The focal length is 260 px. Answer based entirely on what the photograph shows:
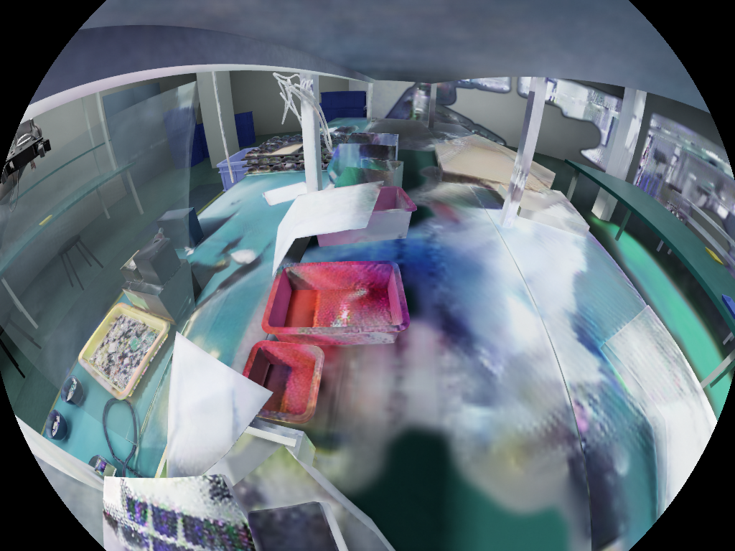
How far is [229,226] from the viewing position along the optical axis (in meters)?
0.688

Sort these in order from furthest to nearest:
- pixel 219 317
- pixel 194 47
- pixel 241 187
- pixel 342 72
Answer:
pixel 241 187 → pixel 342 72 → pixel 219 317 → pixel 194 47

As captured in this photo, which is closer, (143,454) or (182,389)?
(182,389)

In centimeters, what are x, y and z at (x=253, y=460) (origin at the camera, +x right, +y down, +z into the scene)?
(-11.3, 18.4, 19.6)

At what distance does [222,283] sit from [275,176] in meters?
0.663

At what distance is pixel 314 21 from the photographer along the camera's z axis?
17.2 centimetres

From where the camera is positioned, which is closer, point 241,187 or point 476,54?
point 476,54

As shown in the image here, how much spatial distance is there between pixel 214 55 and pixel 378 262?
1.312ft

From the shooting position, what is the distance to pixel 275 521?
3.52 inches

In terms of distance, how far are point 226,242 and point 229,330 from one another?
312mm

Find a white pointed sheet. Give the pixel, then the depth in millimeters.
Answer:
[230,408], 162 millimeters

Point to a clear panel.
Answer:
(97, 264)

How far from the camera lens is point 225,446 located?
0.494ft

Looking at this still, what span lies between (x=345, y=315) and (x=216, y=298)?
0.270m

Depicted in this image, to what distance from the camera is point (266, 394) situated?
16.2 centimetres

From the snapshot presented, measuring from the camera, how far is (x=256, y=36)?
195 mm

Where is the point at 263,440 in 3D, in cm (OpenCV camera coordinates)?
(-10.6, 16.8, 21.5)

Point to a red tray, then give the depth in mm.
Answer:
(369, 313), 451 mm

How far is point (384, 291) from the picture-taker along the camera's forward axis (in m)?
0.493

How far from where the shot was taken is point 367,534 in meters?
0.109
